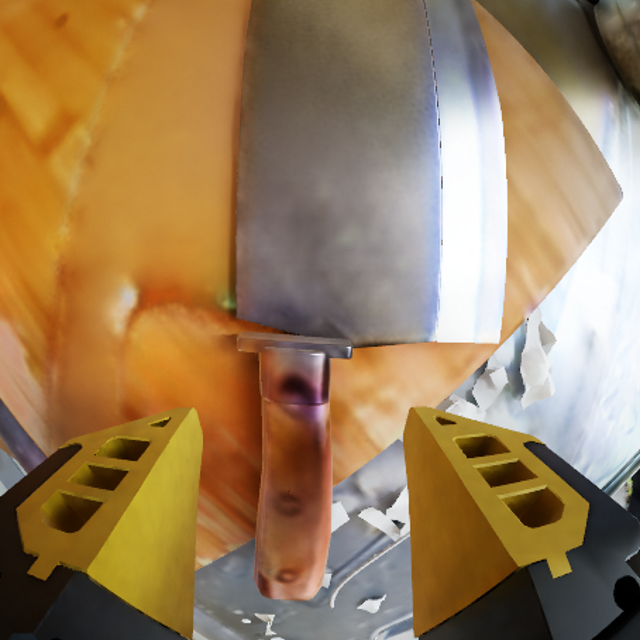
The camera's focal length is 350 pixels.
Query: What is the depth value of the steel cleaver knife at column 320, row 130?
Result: 4.0 inches.
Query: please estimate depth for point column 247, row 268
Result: 4.2 inches.
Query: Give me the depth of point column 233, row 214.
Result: 4.3 inches.
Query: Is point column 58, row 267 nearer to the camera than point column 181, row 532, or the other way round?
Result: Point column 181, row 532.
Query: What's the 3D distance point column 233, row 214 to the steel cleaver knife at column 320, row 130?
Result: 1.6 inches.
